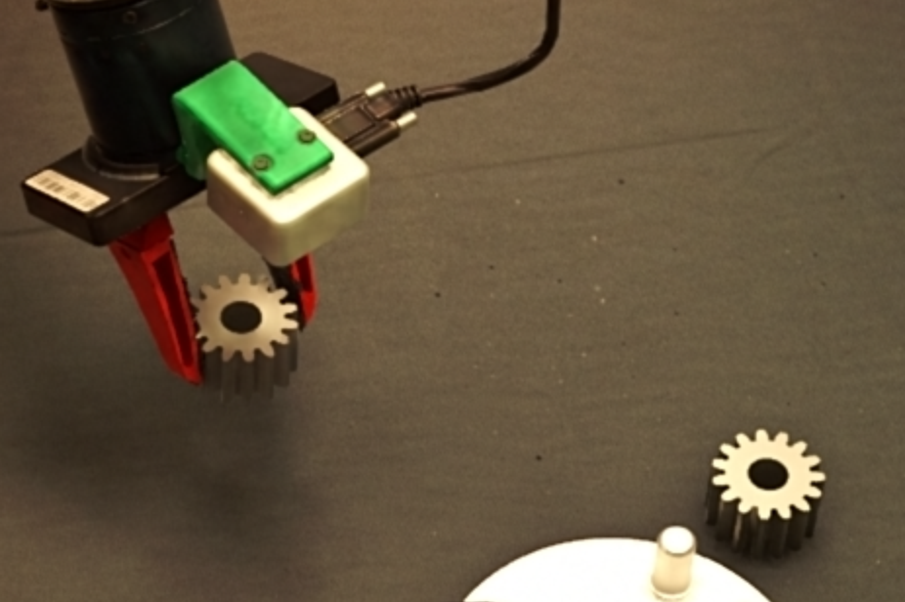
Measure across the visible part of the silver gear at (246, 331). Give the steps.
True size ≈ 4.3 cm
Opposite edges: (240, 277), (254, 392)
Size in the image = sqrt((254 - 240)^2 + (392 - 277)^2) = 116 px
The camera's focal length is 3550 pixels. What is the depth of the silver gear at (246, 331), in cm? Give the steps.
Distance = focal length * true size / size in the image = 3550 * 4.3 / 116 = 131.6 cm
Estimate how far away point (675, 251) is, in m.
1.411
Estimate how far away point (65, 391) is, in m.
1.361
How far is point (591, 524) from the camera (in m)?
1.330
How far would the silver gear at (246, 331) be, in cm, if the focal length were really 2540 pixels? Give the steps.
Distance = focal length * true size / size in the image = 2540 * 4.3 / 116 = 94.2 cm
